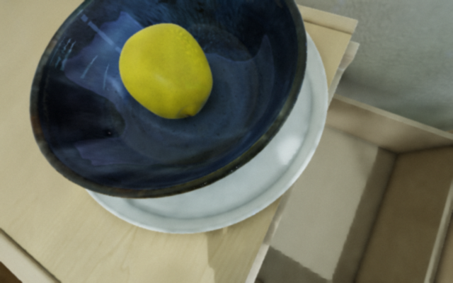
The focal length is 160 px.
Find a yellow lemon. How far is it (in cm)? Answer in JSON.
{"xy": [180, 74], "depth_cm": 10.1}
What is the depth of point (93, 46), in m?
0.143
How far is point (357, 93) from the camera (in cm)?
38.3
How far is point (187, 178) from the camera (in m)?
0.086
